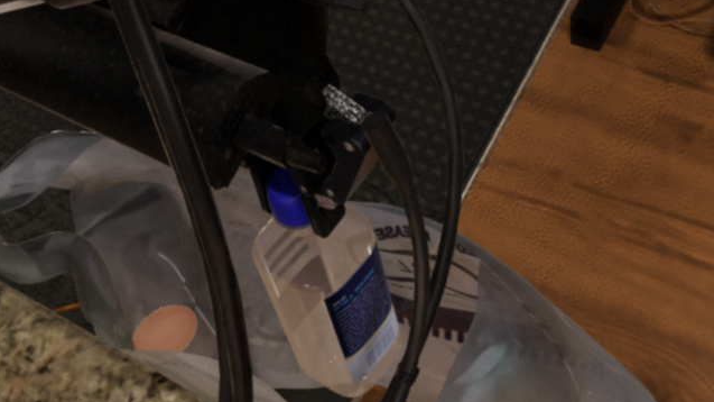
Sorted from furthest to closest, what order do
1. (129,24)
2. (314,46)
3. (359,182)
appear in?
1. (359,182)
2. (314,46)
3. (129,24)

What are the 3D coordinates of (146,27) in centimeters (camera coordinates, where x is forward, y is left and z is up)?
(20.9, 4.9, 4.0)

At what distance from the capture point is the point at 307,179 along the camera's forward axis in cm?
45.2

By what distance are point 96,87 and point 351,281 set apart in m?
0.231

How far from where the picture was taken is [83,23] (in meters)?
0.338

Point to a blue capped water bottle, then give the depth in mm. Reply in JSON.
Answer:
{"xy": [344, 305], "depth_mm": 525}

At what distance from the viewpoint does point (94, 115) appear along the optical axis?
1.075 feet

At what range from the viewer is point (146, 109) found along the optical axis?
31.5 cm

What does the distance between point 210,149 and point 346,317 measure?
0.250 m

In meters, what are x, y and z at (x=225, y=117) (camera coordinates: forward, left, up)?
(0.303, 0.044, 0.028)

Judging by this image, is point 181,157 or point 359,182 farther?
point 359,182

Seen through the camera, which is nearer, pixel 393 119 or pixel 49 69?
pixel 49 69

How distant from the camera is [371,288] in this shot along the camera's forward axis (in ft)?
1.778

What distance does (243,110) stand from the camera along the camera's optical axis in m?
0.309

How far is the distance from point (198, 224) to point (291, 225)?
28.0 centimetres

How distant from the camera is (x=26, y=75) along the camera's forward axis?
13.46 inches

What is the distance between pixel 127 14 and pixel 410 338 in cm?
18.9

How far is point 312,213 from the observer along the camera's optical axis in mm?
481
